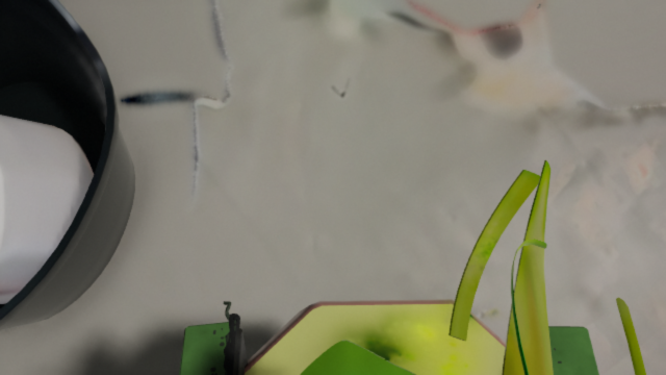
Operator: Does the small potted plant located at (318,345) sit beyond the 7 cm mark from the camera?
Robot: yep
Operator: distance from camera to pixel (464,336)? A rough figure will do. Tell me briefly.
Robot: The depth is 6 cm.
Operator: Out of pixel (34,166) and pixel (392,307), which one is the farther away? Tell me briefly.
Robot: It's pixel (34,166).
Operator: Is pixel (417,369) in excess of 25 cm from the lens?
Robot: nope
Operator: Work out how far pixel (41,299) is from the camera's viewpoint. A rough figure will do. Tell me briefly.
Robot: The depth is 20 cm.
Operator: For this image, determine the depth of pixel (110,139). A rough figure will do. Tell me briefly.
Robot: 18 cm or so.
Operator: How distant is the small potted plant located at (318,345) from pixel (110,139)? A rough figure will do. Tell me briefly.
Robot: About 10 cm, straight-line.
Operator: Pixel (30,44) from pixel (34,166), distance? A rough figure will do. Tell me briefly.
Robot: Somewhere around 4 cm.
